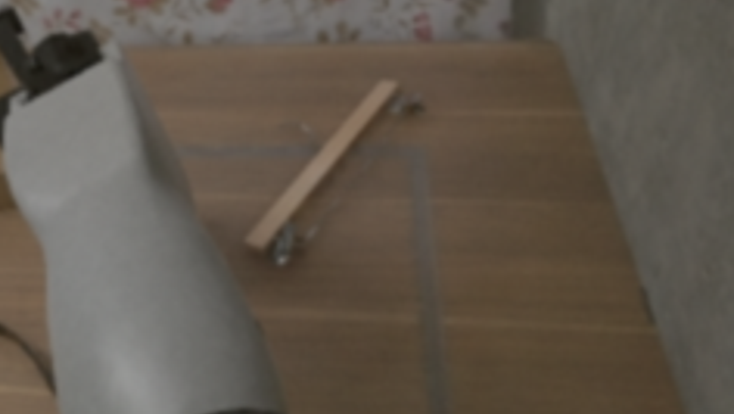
Is the wooden hanger at 377,104 located more distant from the camera compared to the spot at 315,306?
Yes.
What is the depth value of the spot at 4,225?
Roughly 84.1 centimetres.
From where the camera stands, is the spot at 548,7 or the spot at 387,263 closer?
The spot at 387,263.
I want to know how far the spot at 548,178 is from the wooden hanger at 377,104.
Roughly 24.4 centimetres.
Which is closest to the camera between the spot at 701,185 and the spot at 548,178?
The spot at 701,185.
How far is the spot at 461,191 located from the spot at 315,306?
Roughly 24.7 centimetres.
Estimate the distance that separates the spot at 701,185 and the spot at 387,263.
Roughly 31.5 centimetres.
Estimate depth: the spot at 461,191.
Roughly 90.1 centimetres.
